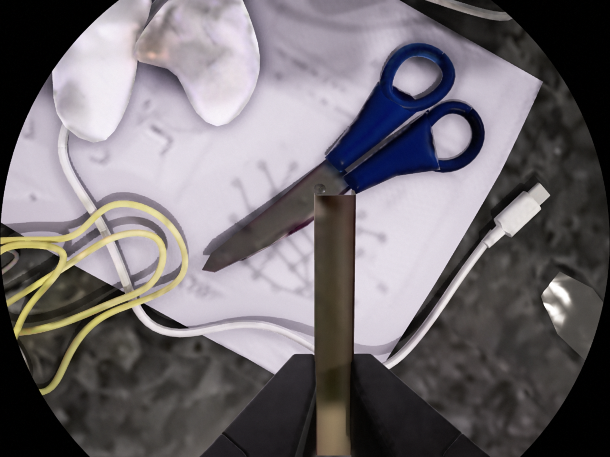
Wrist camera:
From the viewpoint of this photo, the blue handled scissors at pixel (388, 106) is 262mm away.
From the lens, the spot at (465, 140) is about 271mm away.
The depth of the spot at (77, 253) is 253mm.
The spot at (534, 191) sits 271mm from the camera.
As the crow flies, the spot at (161, 203) to the blue handled scissors at pixel (388, 106) is 99mm.
Measured point to point, the spot at (185, 208) and the spot at (77, 253) are 45mm apart.
